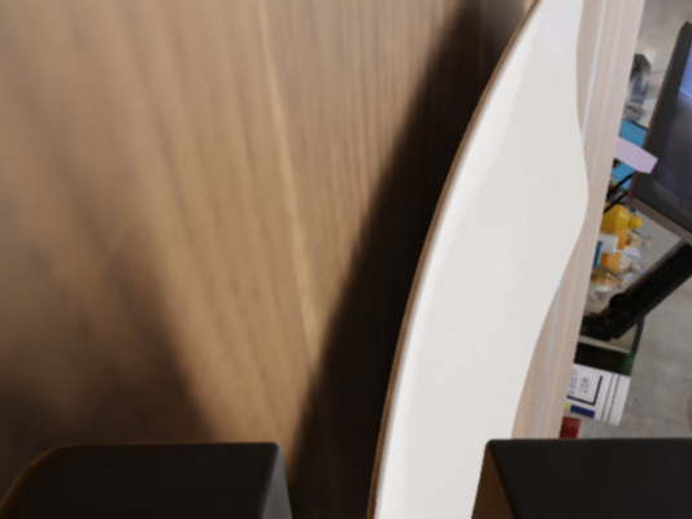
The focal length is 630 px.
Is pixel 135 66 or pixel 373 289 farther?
pixel 373 289

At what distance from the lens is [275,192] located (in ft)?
0.361

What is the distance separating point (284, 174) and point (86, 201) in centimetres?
4.2

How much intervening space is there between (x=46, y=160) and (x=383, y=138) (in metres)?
0.088

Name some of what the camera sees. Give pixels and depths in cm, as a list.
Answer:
- white plate [503, 306]: 28.9 cm

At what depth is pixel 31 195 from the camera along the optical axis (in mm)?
68

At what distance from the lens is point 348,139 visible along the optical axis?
0.425ft

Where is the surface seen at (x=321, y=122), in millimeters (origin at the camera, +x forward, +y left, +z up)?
(118, 5, 25)

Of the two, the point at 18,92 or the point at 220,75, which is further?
the point at 220,75

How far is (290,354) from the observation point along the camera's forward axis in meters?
0.129

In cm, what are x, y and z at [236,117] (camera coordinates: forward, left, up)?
(9.6, 1.6, 2.1)

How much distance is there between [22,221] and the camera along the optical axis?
0.068 metres

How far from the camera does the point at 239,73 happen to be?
0.308 feet

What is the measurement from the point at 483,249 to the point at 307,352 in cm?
11.6

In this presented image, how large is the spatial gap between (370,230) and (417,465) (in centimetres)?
10.2

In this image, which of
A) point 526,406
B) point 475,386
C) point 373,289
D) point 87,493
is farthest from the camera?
point 526,406

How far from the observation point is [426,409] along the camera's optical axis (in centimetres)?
21.1

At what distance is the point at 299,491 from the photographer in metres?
0.148
